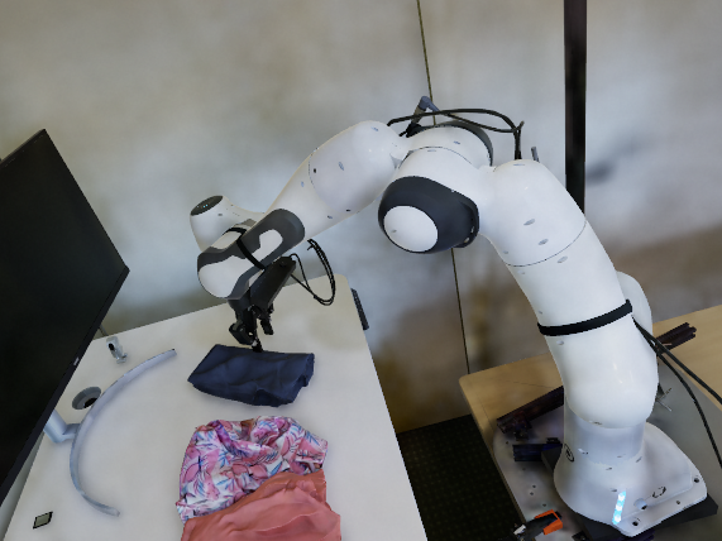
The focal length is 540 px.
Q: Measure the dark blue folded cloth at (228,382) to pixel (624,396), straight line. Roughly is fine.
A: Roughly 0.7 m.
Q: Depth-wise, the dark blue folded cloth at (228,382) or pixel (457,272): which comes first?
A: The dark blue folded cloth at (228,382).
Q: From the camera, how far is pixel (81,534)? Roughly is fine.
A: Roughly 0.9 m.
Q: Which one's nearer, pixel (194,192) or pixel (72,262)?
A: Pixel (72,262).
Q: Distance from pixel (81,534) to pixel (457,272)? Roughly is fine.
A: Roughly 1.2 m.
